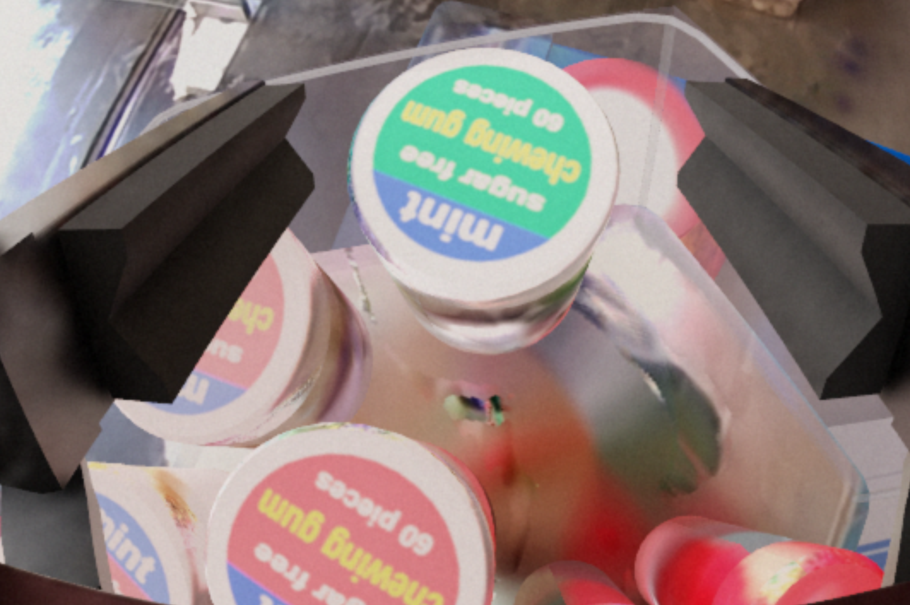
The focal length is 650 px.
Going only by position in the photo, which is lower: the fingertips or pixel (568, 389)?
pixel (568, 389)

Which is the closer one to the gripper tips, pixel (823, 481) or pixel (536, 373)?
pixel (536, 373)

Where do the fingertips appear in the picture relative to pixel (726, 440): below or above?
above

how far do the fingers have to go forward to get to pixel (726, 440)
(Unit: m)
0.017

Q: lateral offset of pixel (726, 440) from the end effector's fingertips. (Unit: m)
right by 0.065

